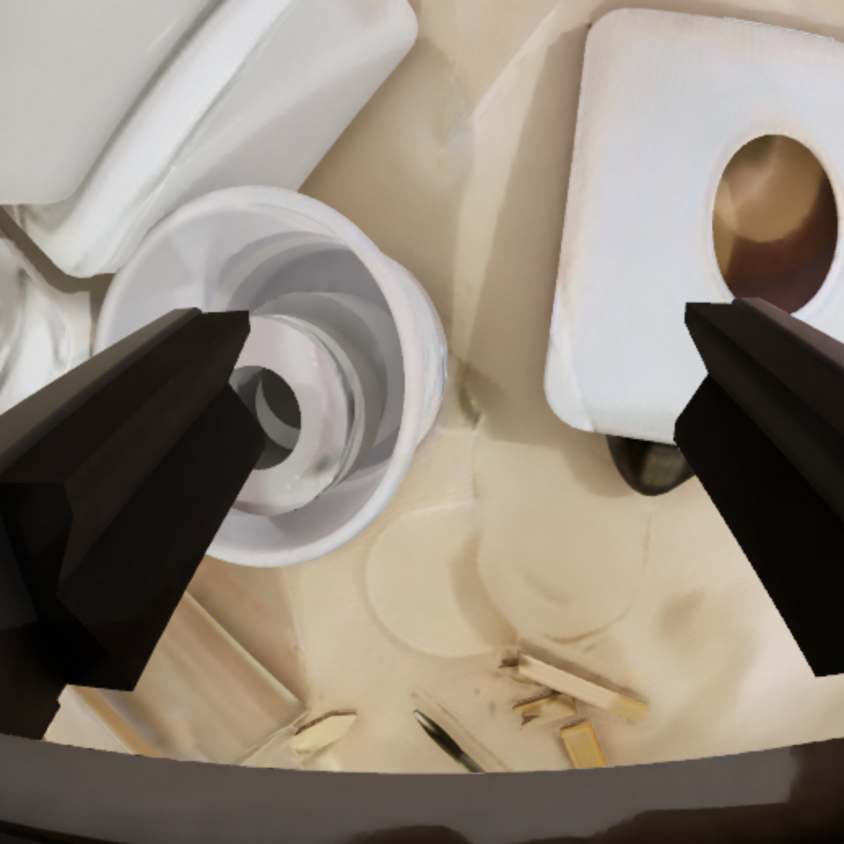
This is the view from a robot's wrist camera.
- L/R of point <274, 334> w.r.t. gripper: left
- tool tip to point <274, 334> along axis: 7.0 centimetres
